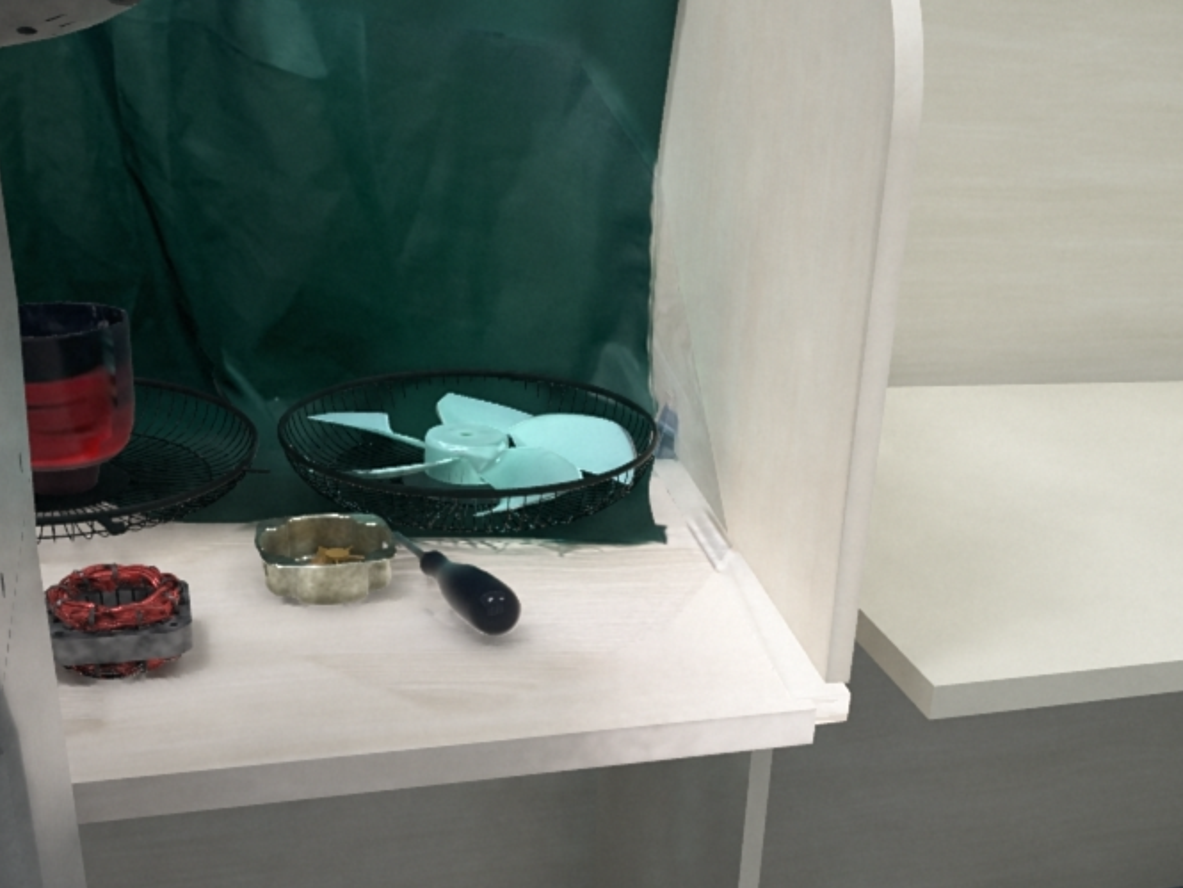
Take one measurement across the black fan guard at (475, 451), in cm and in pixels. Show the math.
True size ~ 29.2 cm
Opposite edges: (284, 451), (654, 451)
Apparent size = 654 - 284 = 370 px
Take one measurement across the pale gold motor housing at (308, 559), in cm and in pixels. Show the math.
True size ~ 8.0 cm
Opposite edges: (261, 559), (390, 559)
Apparent size = 390 - 261 = 129 px
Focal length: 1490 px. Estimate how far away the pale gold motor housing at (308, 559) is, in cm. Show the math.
Depth = focal length * true size / apparent size = 1490 * 8.0 / 129 = 92.4 cm
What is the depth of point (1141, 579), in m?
1.161
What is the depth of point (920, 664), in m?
0.989
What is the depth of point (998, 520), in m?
1.246
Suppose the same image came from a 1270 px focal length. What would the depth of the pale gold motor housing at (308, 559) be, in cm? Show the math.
Depth = focal length * true size / apparent size = 1270 * 8.0 / 129 = 78.8 cm
